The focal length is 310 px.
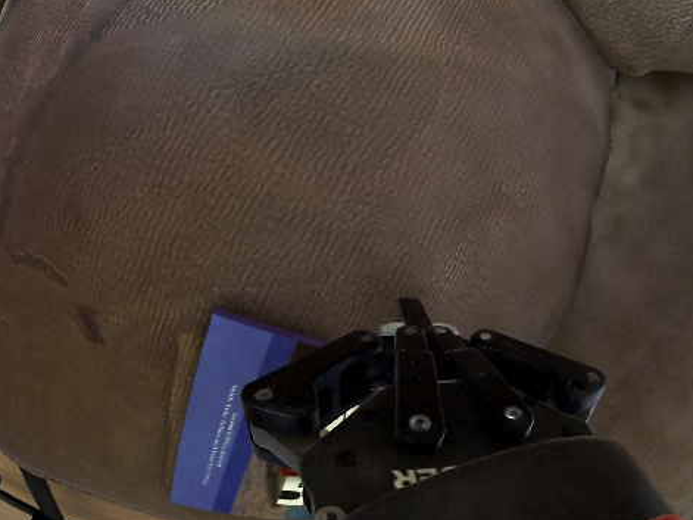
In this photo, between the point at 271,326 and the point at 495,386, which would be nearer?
the point at 495,386

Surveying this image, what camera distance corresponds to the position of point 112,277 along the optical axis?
0.412 feet

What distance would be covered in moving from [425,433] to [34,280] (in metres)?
0.193

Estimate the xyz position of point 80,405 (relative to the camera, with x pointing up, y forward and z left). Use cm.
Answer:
(-8.8, 12.6, 16.4)

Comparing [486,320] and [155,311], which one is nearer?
[155,311]

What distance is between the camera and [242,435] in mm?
155

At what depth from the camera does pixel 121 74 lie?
0.335ft

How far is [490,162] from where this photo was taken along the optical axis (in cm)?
17.6

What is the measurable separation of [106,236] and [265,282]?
8.7 cm

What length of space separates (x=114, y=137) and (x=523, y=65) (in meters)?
0.253

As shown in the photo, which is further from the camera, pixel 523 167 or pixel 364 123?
pixel 523 167

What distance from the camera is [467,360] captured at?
0.299 ft

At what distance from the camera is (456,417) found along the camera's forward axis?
0.243ft

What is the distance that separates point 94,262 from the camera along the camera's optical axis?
12.1cm

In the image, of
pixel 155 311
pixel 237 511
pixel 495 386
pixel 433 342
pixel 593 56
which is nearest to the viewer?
pixel 495 386

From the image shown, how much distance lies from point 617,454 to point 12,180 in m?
0.236

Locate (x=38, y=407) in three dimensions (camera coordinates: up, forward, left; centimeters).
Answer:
(-9.4, 11.4, 20.2)

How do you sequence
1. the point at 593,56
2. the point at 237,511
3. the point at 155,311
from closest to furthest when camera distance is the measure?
the point at 155,311
the point at 237,511
the point at 593,56

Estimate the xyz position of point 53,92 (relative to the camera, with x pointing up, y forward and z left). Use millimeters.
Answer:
(84, 89, 146)

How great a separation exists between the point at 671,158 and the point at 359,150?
0.309m

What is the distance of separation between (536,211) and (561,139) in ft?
0.222

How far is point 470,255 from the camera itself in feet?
0.612

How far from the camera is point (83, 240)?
11.6cm
